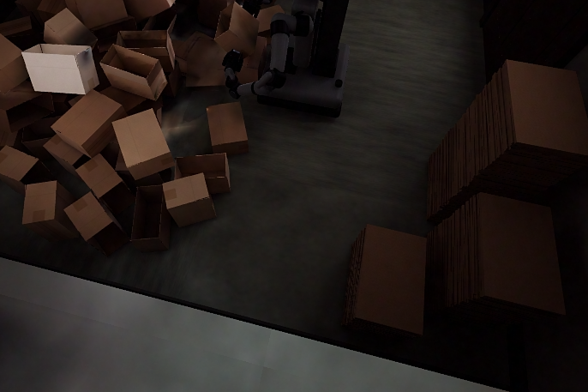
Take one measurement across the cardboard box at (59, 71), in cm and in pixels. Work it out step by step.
True size ≈ 23.3 cm
Opposite edges: (59, 92), (61, 44)
Size in the image = √((61 - 59)² + (92 - 44)²) = 48 px
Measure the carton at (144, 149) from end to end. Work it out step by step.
True size ≈ 28.6 cm
Opposite edges: (131, 114), (153, 173)
Size in the image = √((153 - 131)² + (173 - 114)²) = 63 px
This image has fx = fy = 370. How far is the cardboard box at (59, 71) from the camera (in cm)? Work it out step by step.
Distance = focal length × true size / size in the image = 370 × 23.3 / 48 = 179.6 cm
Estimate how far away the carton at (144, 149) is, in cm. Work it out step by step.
Distance = focal length × true size / size in the image = 370 × 28.6 / 63 = 168.0 cm
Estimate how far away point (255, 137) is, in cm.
212.8
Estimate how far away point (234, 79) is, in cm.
190.3
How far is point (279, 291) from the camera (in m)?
1.716
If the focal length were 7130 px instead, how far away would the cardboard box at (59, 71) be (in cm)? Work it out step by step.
Distance = focal length × true size / size in the image = 7130 × 23.3 / 48 = 3461.0 cm
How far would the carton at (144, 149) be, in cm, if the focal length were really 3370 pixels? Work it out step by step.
Distance = focal length × true size / size in the image = 3370 × 28.6 / 63 = 1529.9 cm
